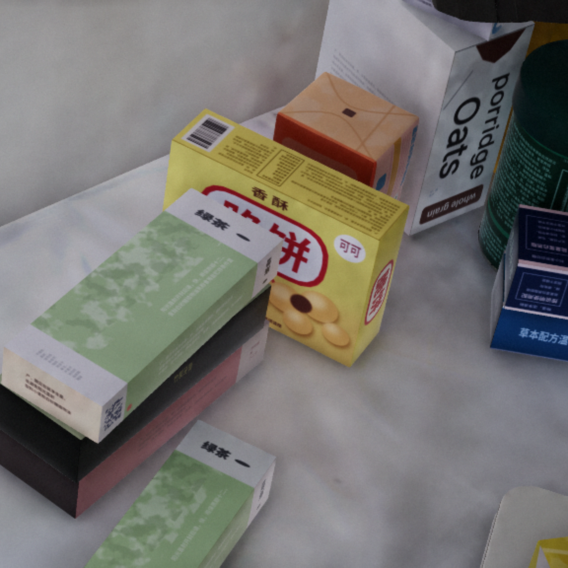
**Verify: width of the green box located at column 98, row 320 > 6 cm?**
Yes.

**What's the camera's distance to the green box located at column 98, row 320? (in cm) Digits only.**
114.2

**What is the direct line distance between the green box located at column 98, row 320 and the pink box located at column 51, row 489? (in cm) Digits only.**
10.9

